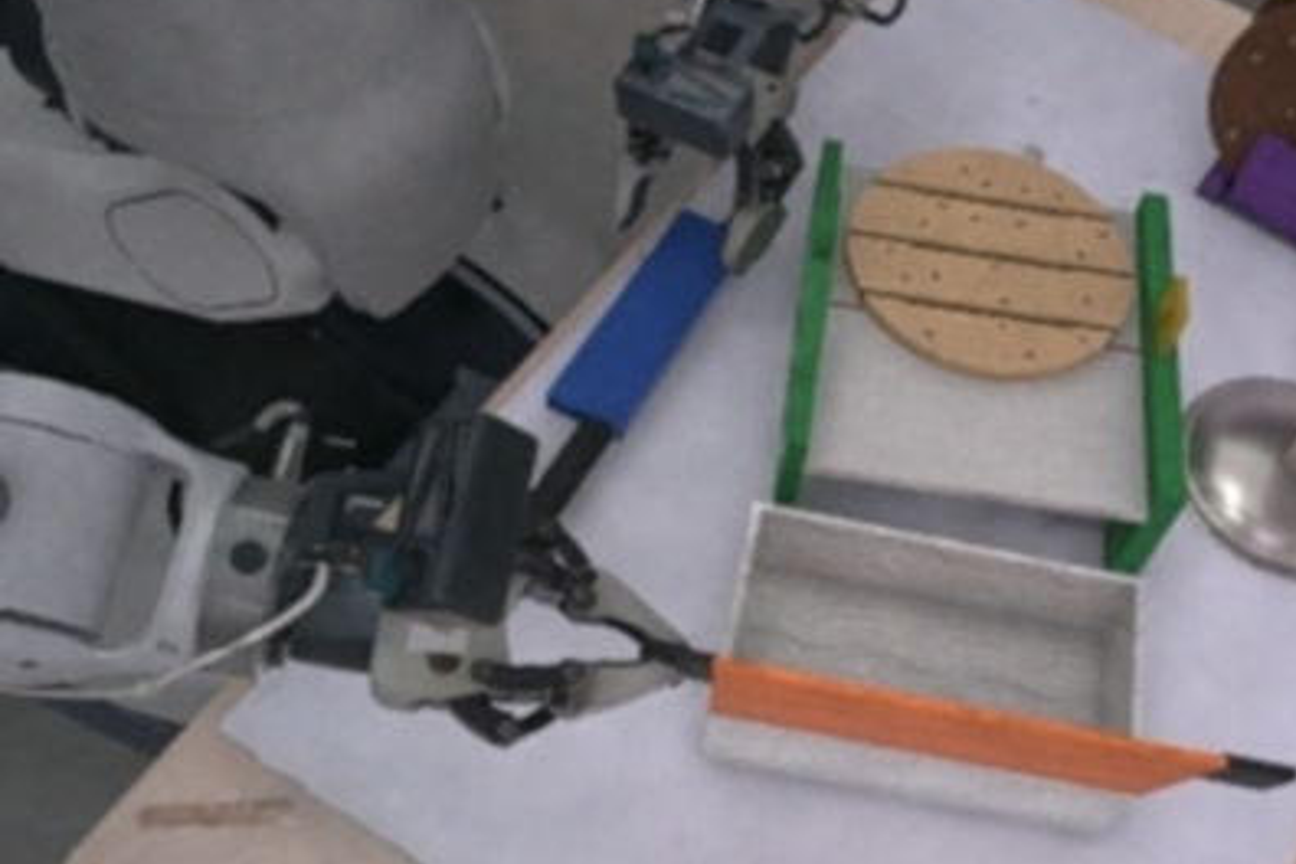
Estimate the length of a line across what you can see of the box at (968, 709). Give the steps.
Actual span ≈ 13.3 cm
Edge pixels: (950, 805), (1001, 549)
Span in pixels = √((1001 − 950)² + (805 − 549)²) = 261 px
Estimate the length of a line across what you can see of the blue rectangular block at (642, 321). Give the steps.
Actual span ≈ 5.3 cm
Edge pixels: (613, 301), (683, 349)
Span in pixels = √((683 − 613)² + (349 − 301)²) = 85 px
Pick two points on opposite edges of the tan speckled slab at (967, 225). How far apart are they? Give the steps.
Actual span ≈ 16.5 cm
Edge pixels: (854, 207), (1128, 252)
Span in pixels = √((1128 − 854)² + (252 − 207)²) = 278 px
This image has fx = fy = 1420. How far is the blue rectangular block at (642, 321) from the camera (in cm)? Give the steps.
Distance from the camera = focal length × actual span ÷ span in pixels = 1420 × 5.3 ÷ 85 = 88.5 cm
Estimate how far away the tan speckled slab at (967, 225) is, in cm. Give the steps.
Distance from the camera = focal length × actual span ÷ span in pixels = 1420 × 16.5 ÷ 278 = 84.3 cm
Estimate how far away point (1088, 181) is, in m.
0.99
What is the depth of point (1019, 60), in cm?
105.0
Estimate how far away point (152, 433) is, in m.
0.52
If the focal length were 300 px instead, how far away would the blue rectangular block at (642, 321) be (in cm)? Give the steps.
Distance from the camera = focal length × actual span ÷ span in pixels = 300 × 5.3 ÷ 85 = 18.7 cm
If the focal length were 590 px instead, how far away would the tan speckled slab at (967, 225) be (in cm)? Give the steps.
Distance from the camera = focal length × actual span ÷ span in pixels = 590 × 16.5 ÷ 278 = 35.0 cm
